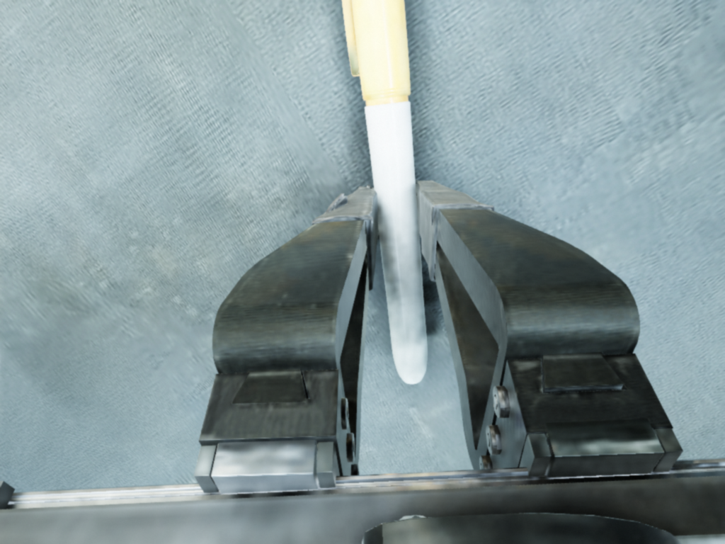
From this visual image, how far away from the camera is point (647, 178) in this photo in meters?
0.155

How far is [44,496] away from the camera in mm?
71

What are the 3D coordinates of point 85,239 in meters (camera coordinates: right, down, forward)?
(-0.092, -0.011, 0.164)

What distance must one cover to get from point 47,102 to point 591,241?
0.577 ft

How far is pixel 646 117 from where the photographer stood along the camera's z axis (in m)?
0.149

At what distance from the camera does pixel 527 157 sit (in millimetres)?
153

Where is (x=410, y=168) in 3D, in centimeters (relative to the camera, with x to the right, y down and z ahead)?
(1.3, -2.9, 13.6)

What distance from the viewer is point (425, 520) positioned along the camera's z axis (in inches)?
1.87

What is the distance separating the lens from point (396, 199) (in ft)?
0.448

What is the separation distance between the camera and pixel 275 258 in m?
0.097

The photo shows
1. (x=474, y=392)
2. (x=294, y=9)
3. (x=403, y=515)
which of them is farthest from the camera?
(x=294, y=9)

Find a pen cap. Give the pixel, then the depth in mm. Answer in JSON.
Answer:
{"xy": [382, 52], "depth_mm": 124}

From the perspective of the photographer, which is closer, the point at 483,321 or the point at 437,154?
the point at 483,321

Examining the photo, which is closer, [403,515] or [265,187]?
[403,515]

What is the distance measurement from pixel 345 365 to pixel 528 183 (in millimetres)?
87

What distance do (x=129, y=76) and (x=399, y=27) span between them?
0.082 m

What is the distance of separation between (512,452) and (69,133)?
15.4 cm

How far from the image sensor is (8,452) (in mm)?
193

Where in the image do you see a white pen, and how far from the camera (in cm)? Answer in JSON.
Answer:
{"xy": [406, 315], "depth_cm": 14.8}
